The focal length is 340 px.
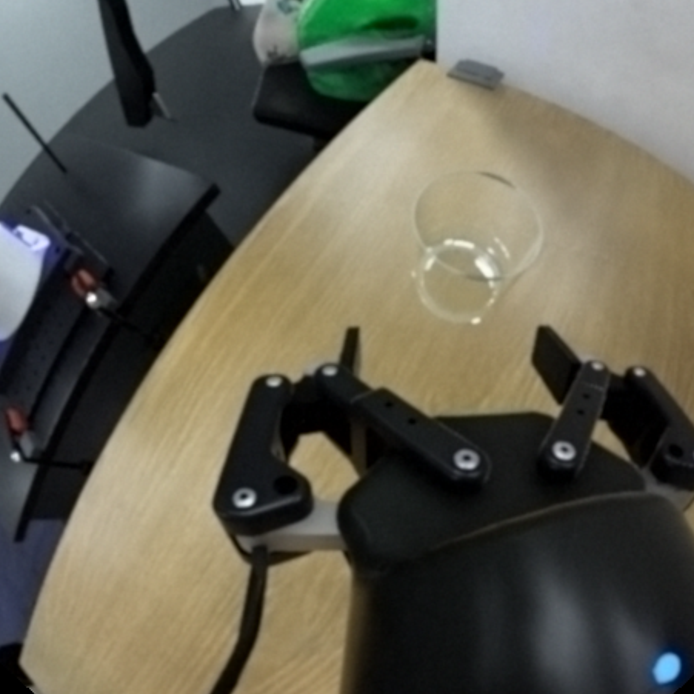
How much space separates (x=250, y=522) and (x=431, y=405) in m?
0.20

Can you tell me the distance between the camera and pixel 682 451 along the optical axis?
0.06 metres

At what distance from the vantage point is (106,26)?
0.63 m

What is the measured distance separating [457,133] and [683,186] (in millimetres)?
319

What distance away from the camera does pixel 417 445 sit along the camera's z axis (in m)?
0.08

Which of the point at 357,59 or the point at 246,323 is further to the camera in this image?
the point at 357,59

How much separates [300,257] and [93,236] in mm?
338

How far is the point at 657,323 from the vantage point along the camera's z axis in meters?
0.22

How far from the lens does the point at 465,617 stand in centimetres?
3.2

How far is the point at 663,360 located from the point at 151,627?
52.9 cm

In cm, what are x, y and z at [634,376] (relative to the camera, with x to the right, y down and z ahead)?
(10.6, 1.4, 9.6)

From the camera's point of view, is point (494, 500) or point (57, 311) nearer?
point (494, 500)

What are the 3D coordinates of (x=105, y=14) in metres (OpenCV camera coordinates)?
(-0.873, -1.117, 0.566)

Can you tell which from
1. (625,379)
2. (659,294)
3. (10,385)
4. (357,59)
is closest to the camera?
(625,379)

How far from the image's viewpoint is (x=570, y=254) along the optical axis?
25.7cm

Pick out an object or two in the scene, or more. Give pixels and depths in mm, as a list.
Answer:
- glass cup (460, 265): 261 mm

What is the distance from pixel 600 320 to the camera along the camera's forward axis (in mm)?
237

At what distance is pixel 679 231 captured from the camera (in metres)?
0.24
